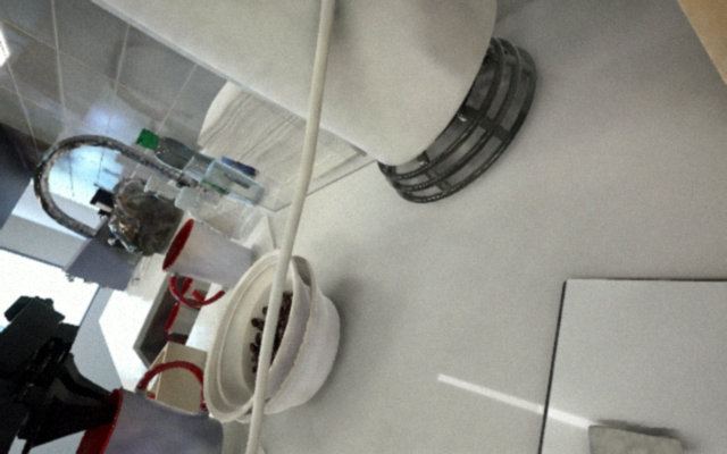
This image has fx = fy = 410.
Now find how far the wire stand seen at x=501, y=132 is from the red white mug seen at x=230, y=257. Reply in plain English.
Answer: Measured point to point, the red white mug seen at x=230, y=257 and the wire stand seen at x=501, y=132 are 46.9 centimeters apart.
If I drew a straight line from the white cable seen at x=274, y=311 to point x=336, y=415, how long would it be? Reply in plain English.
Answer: As the crow flies, the white cable seen at x=274, y=311 to point x=336, y=415 is 13.0 centimeters.
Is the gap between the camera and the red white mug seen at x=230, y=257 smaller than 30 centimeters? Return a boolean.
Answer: False
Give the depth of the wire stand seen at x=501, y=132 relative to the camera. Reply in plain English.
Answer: The photo places the wire stand seen at x=501, y=132 at a depth of 30.8 centimeters.
